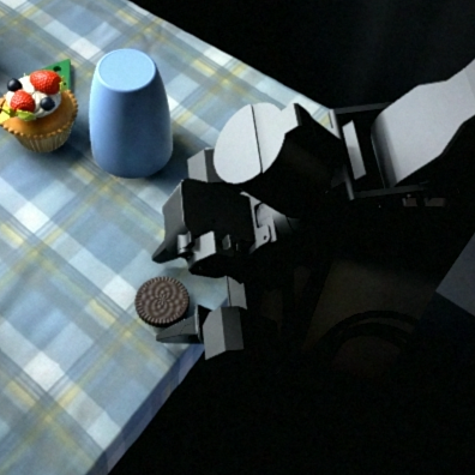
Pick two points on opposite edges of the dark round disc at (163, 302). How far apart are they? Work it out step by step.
Real size ≈ 4.5 cm
Endpoints: (134, 302), (189, 302)
Size in the image = 189 - 134 = 55 px
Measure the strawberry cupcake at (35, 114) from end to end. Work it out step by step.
Real size ≈ 7.4 cm
Endpoints: (19, 142), (58, 74)
Size in the image = √((58 - 19)² + (142 - 74)²) = 78 px
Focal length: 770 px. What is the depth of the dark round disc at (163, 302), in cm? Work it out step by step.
Distance from the camera = focal length · real size / size in the image = 770 · 4.5 / 55 = 63.0 cm
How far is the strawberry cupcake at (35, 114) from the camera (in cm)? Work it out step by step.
Distance from the camera = focal length · real size / size in the image = 770 · 7.4 / 78 = 73.1 cm
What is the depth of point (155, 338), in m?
0.627
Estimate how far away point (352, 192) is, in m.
0.485
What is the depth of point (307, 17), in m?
1.239
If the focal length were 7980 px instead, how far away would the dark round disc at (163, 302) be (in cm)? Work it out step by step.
Distance from the camera = focal length · real size / size in the image = 7980 · 4.5 / 55 = 652.9 cm
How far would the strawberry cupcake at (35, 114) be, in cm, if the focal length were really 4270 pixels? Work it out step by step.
Distance from the camera = focal length · real size / size in the image = 4270 · 7.4 / 78 = 405.1 cm
